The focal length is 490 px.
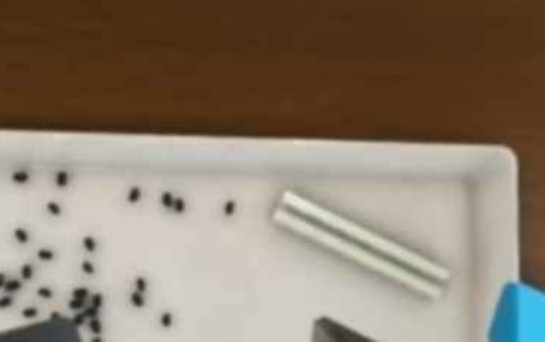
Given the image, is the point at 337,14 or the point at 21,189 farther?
the point at 337,14

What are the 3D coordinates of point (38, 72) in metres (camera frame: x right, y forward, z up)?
(-0.162, 0.345, 0.066)

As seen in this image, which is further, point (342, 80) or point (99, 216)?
point (342, 80)

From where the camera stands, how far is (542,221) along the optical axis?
1.181 feet

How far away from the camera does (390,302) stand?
0.337 meters

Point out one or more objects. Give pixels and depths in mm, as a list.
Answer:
- silver grey aluminium bar (316, 230): 321 mm

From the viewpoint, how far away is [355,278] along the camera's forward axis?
338mm

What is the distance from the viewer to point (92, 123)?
34.2 centimetres

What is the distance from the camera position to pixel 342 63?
36.6 centimetres

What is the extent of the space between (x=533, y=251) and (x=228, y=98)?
0.244 m

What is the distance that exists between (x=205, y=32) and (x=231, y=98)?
1.98 inches

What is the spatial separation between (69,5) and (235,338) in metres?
0.258

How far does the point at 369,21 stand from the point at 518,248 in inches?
7.68

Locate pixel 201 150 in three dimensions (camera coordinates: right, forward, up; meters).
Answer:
(-0.047, 0.321, 0.011)

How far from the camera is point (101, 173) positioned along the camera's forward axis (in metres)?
0.334

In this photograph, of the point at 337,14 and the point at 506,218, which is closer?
the point at 506,218

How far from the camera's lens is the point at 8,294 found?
0.314 m

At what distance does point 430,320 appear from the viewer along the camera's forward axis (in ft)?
1.107
